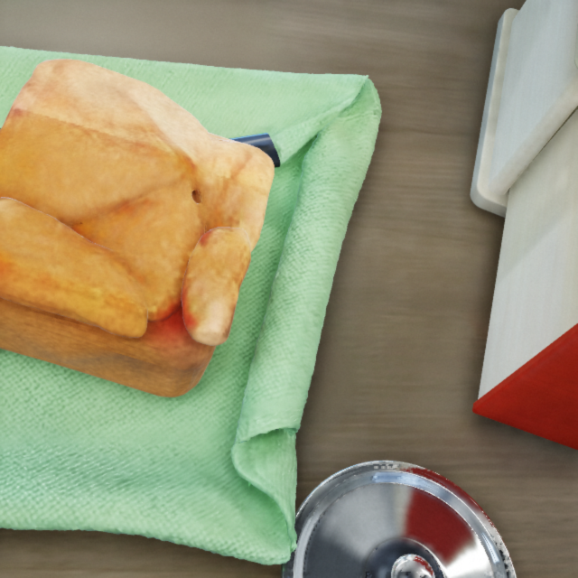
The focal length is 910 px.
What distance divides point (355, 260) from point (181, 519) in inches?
6.03

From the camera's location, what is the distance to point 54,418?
34.3 cm

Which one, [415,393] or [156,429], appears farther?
[415,393]

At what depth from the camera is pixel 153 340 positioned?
320 millimetres

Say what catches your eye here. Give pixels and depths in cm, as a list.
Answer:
- orange block (83,227): 32.3 cm

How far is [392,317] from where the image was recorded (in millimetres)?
413

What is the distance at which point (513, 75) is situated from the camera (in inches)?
19.13

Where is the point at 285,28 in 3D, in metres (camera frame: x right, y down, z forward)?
(-0.002, -0.139, 0.487)

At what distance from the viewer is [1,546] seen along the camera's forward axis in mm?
316

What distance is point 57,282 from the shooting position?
0.993 ft

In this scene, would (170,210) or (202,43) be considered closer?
(170,210)

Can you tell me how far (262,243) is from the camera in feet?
1.337

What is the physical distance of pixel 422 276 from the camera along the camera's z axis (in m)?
0.429

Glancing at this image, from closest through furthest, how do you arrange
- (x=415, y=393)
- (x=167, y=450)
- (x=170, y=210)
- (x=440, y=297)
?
(x=170, y=210) < (x=167, y=450) < (x=415, y=393) < (x=440, y=297)

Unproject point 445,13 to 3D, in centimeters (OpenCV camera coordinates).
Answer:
(9.2, -16.1, 53.1)

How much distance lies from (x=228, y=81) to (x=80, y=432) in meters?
0.189

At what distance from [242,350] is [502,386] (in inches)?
4.24

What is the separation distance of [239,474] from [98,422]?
58 mm
